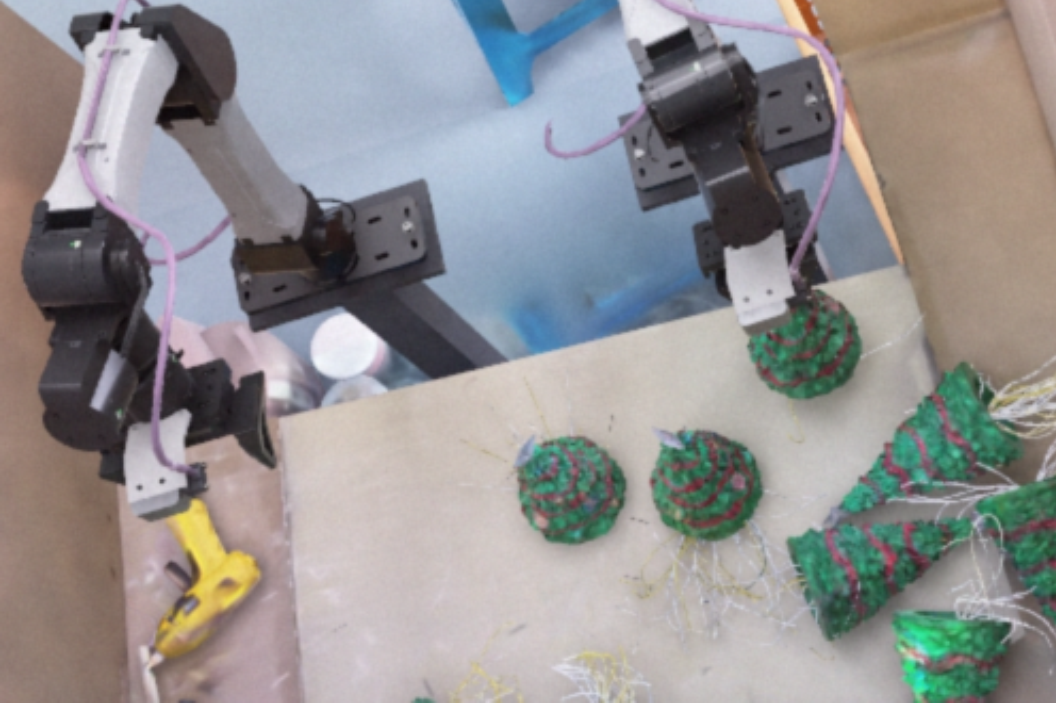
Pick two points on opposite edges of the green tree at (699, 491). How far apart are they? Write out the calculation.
Actual span ≈ 10.2 cm
Edges: (660, 513), (755, 462)
Span in the image = √((755 − 660)² + (513 − 462)²) = 108 px
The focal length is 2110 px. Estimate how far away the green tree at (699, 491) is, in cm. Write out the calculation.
Depth = focal length × actual span / span in the image = 2110 × 10.2 / 108 = 199.3 cm
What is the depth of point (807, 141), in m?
2.053
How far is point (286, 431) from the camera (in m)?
2.123
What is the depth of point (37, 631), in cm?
192.0
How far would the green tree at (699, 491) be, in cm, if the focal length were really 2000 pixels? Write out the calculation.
Depth = focal length × actual span / span in the image = 2000 × 10.2 / 108 = 188.9 cm
